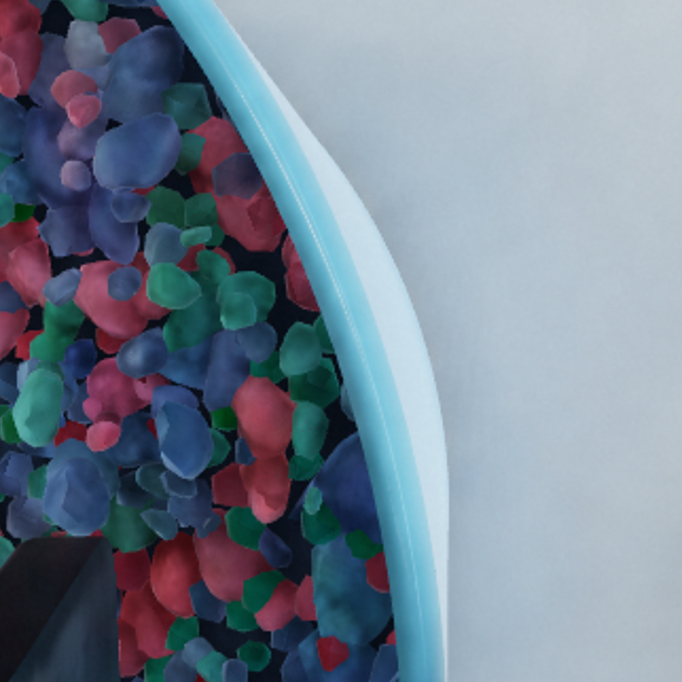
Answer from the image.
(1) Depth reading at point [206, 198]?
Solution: 0.171 m.
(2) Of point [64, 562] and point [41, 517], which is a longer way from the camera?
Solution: Point [41, 517].
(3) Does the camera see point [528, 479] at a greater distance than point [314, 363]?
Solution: Yes.
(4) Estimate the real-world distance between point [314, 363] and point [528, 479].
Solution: 0.039 m.
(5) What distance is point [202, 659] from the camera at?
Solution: 0.180 m.
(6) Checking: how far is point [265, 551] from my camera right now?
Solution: 0.174 m.
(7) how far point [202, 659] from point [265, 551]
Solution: 0.015 m.
